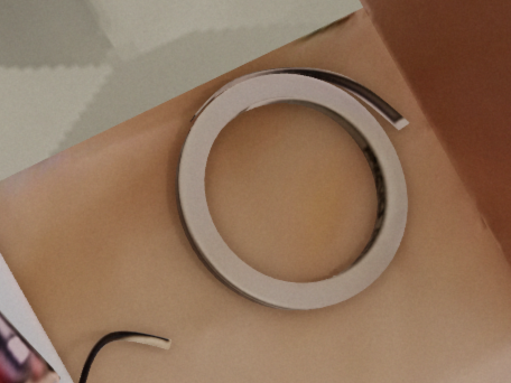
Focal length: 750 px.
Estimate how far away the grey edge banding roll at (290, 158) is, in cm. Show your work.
Physical span ≈ 24.0 cm
Edges: (289, 310), (292, 67)
Span in pixels = √((292 - 289)² + (310 - 67)²) = 243 px
Distance = focal length × physical span / span in pixels = 750 × 24.0 / 243 = 74.1 cm
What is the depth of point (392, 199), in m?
0.743
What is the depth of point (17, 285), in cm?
63.5
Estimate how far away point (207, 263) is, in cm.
68.6
